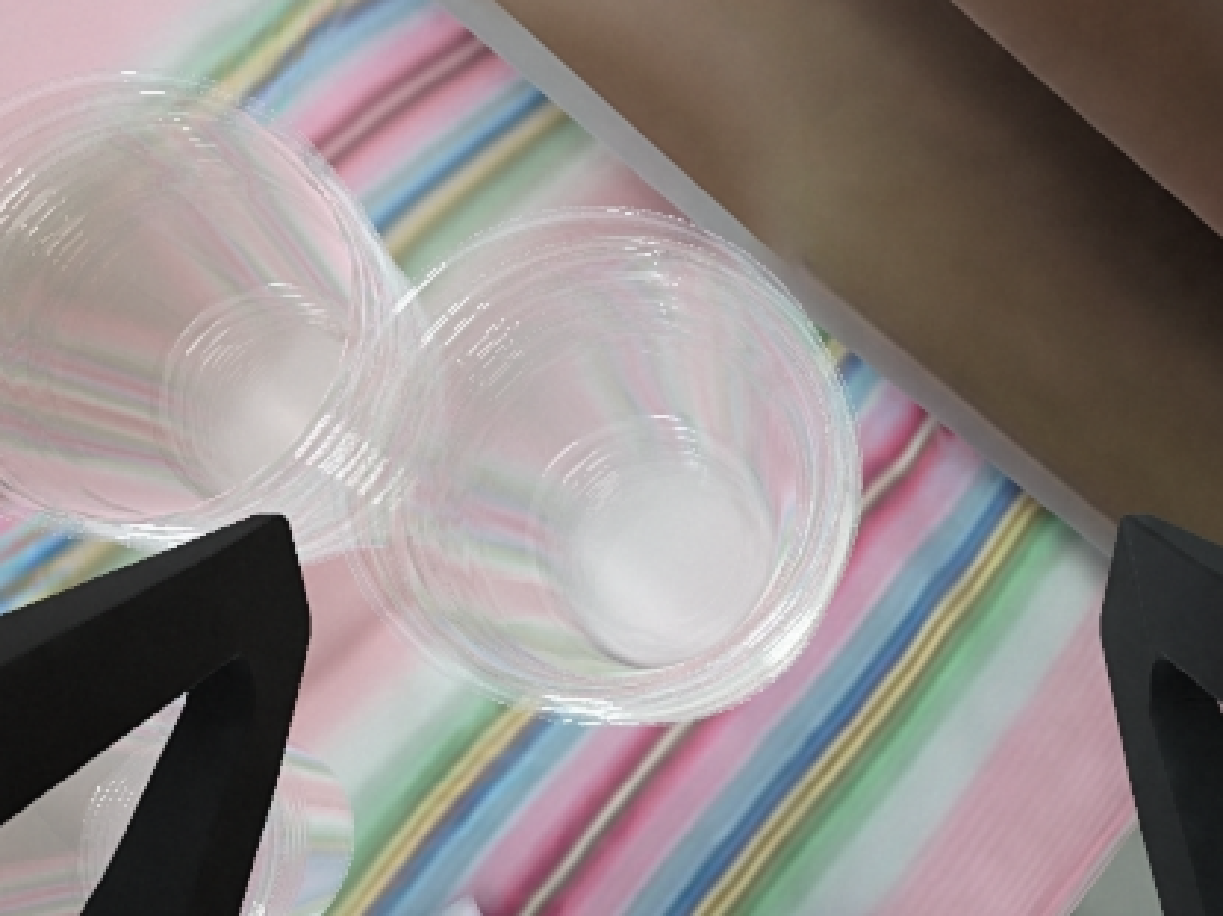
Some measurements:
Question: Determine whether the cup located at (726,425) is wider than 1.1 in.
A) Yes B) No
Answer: A) Yes

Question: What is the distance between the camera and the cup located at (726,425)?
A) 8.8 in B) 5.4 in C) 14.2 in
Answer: A) 8.8 in

